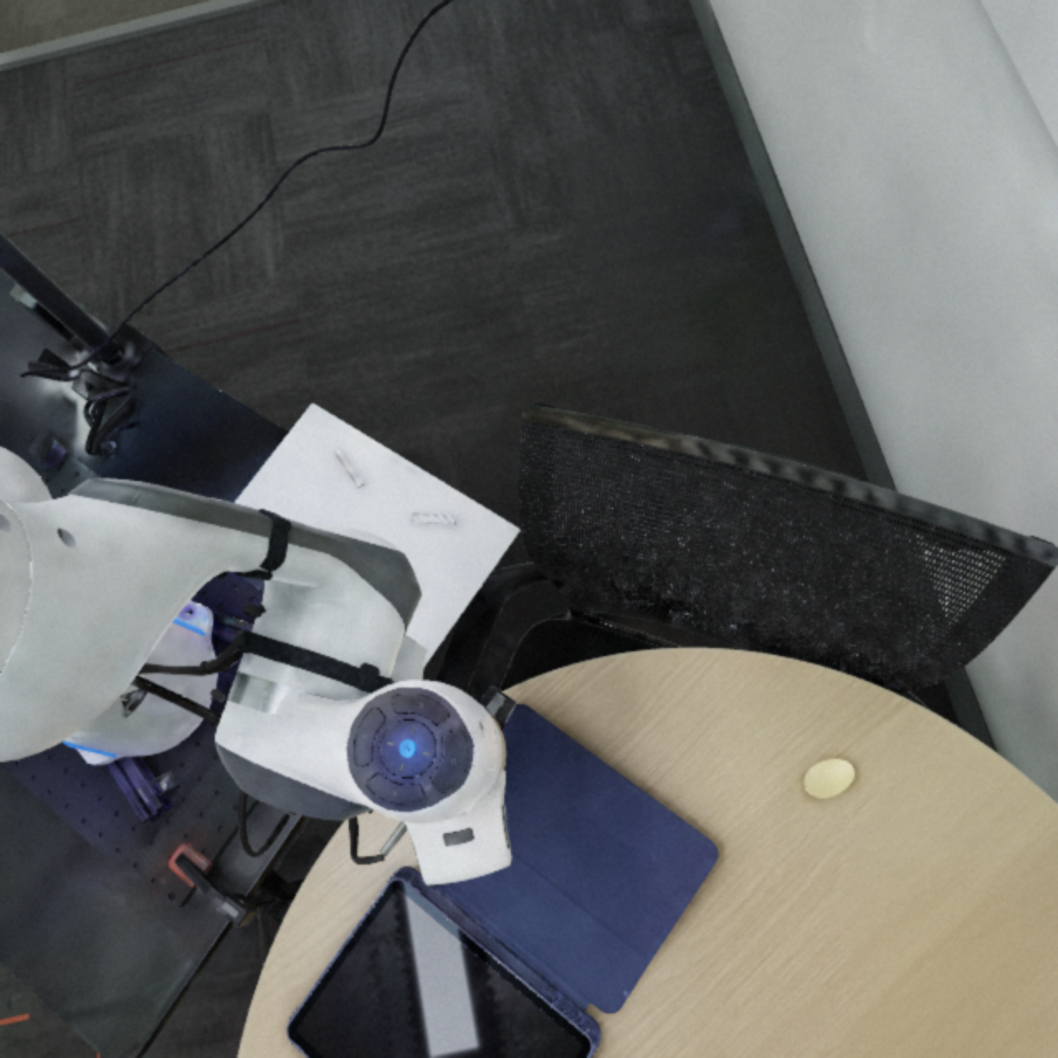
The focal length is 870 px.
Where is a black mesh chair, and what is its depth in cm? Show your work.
Location: (959, 647)
Edges: (527, 553), (986, 647)
Size in the image = sqrt((986 - 527)^2 + (647 - 553)^2) = 469 px
Physical size: about 46.6 cm
Distance from the camera = focal length * physical size / size in the image = 870 * 46.6 / 469 = 86.4 cm
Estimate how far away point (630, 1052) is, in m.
0.827
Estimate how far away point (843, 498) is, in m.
0.771
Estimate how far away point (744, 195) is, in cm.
196.6
